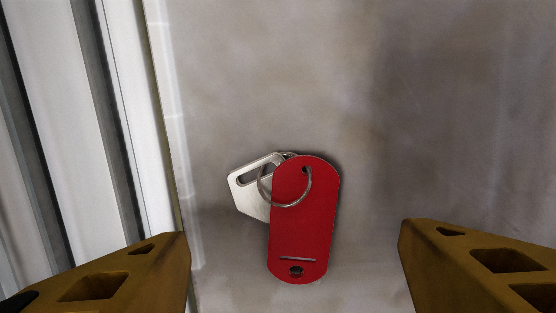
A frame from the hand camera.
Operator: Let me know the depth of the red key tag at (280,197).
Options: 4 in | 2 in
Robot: 4 in
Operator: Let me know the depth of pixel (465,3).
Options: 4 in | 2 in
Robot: 4 in
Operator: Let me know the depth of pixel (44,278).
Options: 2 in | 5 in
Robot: 5 in
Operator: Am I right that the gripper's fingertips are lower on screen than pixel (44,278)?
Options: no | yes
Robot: no
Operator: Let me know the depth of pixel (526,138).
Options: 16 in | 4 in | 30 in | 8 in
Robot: 4 in
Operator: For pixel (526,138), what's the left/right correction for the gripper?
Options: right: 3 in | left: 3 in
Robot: right: 3 in
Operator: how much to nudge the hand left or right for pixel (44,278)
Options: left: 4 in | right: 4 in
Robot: left: 4 in
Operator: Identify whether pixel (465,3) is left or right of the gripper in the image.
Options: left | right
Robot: right
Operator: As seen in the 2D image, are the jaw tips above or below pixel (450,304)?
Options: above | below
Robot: above
